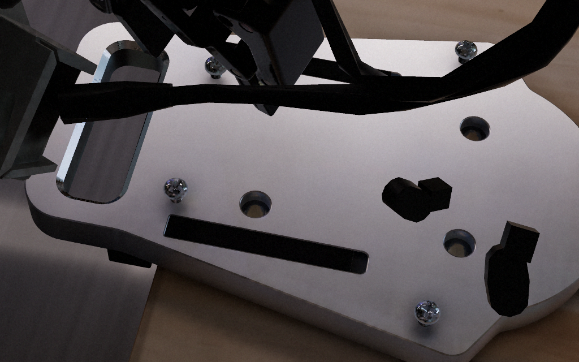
[INFO] 3D dist pixel (551, 173) to pixel (103, 251): 91.0cm
[INFO] straight-line distance pixel (441, 270) to pixel (245, 238): 9.3cm
[INFO] pixel (441, 270) depth value: 54.5cm
[INFO] pixel (103, 251) vs pixel (245, 238) nearer camera: pixel (245, 238)
[INFO] pixel (33, 82) observed depth: 29.4cm
[INFO] depth to pixel (324, 147): 58.2cm
[INFO] camera-to-pixel (578, 184) distance: 57.6cm
[INFO] Euclidean distance pixel (578, 184) to pixel (33, 82): 35.1cm
